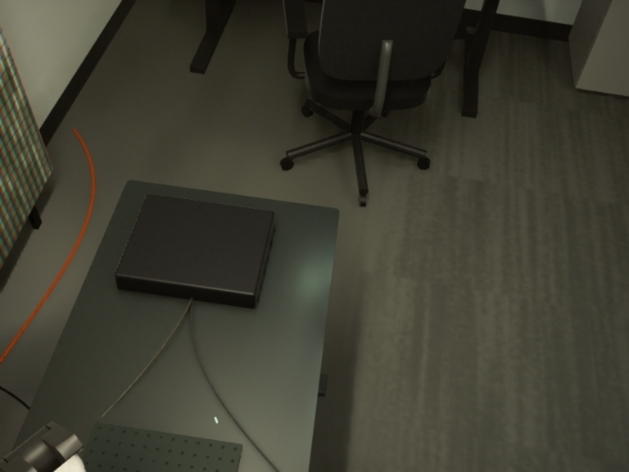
Prompt: The dark grey flat box at column 205, row 260 is how far from the camera in m? Return JSON.
Response: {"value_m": 1.72}

Prompt: I want the one farther from the camera, the point at column 56, row 427 or the point at column 358, row 227. Return JSON.
Response: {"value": "point at column 358, row 227"}

Prompt: Find the distance between the dark grey flat box at column 205, row 260 and the point at column 35, row 180. Measure in m. Return JSON.
Response: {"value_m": 1.22}

